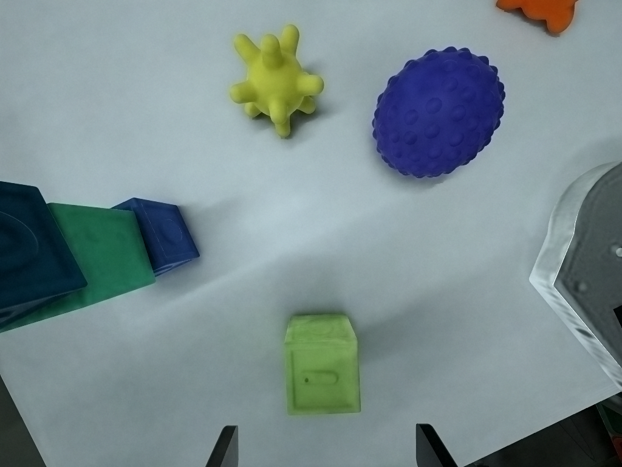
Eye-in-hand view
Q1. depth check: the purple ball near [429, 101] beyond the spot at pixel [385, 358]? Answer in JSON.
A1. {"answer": false}

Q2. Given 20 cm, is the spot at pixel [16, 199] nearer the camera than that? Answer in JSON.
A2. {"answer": true}

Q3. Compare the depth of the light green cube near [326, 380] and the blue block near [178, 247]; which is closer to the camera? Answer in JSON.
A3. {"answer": "light green cube"}

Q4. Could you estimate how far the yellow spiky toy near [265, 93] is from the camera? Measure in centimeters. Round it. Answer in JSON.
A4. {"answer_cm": 17}

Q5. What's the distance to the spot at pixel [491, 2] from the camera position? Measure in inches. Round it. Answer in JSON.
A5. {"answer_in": 8}

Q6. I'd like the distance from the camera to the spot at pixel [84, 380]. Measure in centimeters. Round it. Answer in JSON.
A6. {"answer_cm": 22}

